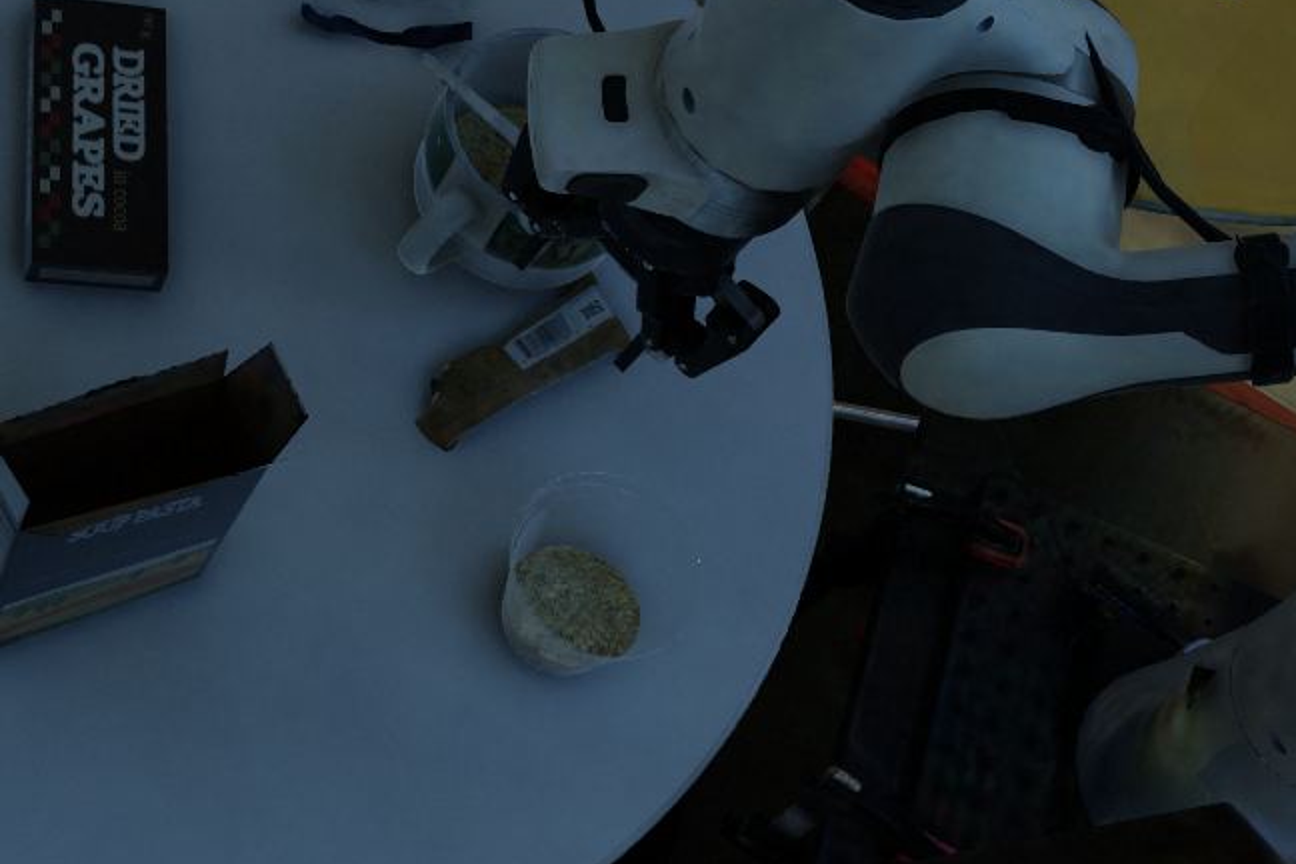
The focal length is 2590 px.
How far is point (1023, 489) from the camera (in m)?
1.612
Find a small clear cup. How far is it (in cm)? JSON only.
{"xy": [663, 549], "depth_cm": 124.5}
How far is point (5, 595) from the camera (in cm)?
109.7
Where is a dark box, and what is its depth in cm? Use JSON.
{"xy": [71, 177], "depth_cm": 125.6}
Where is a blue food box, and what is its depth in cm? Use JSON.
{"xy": [77, 497], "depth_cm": 115.7}
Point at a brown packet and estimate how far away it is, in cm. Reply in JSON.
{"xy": [561, 347], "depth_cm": 132.5}
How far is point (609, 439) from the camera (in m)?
1.328
